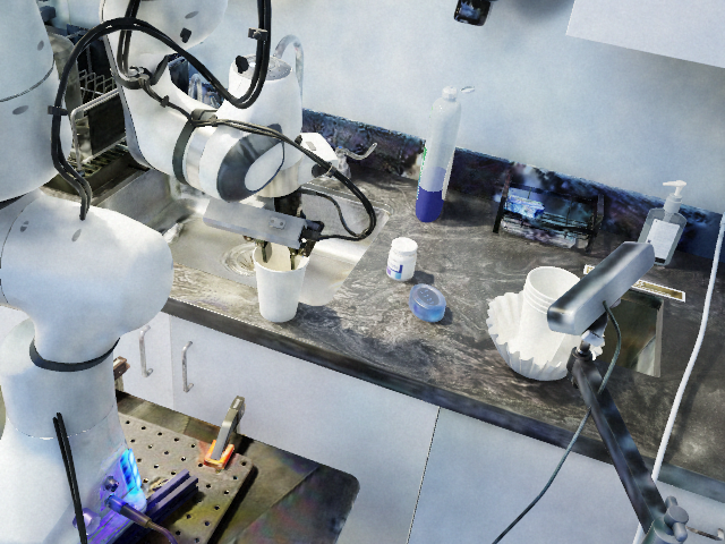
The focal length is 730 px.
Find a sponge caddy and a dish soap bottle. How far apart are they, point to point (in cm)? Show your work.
Sponge caddy: pixel (588, 247), depth ≈ 141.0 cm
Dish soap bottle: pixel (444, 115), depth ≈ 133.9 cm
Difference in the image plane ≈ 37.5 cm
Depth difference = 141.0 − 133.9 = 7.1 cm
Distance = √(difference in the image plane² + depth difference²) = √(37.5² + 7.1²) = 38.2 cm
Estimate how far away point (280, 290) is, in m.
1.104
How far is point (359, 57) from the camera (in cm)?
152.4
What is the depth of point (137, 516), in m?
0.801
